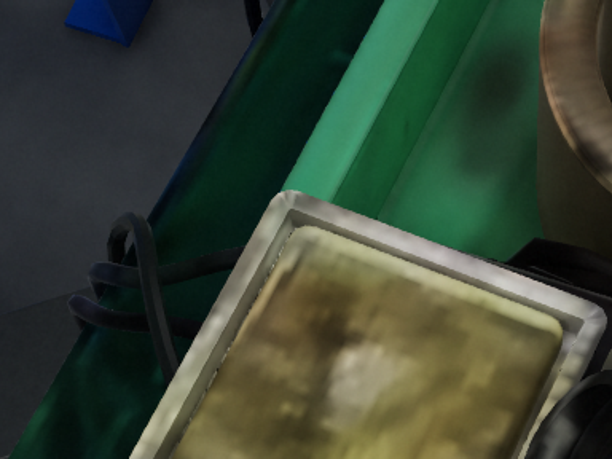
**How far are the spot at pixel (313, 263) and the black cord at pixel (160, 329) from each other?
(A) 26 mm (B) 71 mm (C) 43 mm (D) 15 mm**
B

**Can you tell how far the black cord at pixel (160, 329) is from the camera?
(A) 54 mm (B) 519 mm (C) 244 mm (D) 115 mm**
B

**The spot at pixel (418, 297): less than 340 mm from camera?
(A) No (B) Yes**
A

